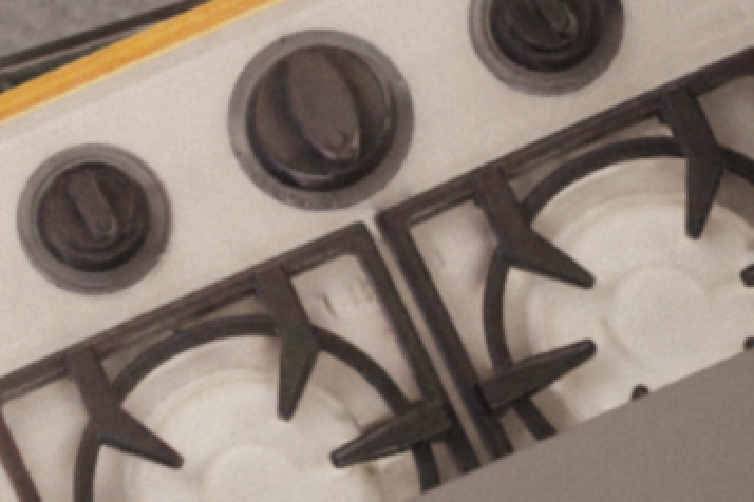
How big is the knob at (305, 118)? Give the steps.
Real size ~ 4.8 cm
Opposite edges: (245, 118), (397, 118)
Size in the image = 397 - 245 = 152 px
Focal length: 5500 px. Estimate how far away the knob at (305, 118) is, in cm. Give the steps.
Depth = focal length * real size / size in the image = 5500 * 4.8 / 152 = 173.7 cm
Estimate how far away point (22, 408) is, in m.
1.738
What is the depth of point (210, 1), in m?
1.834
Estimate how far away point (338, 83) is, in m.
1.735
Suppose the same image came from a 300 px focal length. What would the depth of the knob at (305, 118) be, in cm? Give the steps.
Depth = focal length * real size / size in the image = 300 * 4.8 / 152 = 9.5 cm
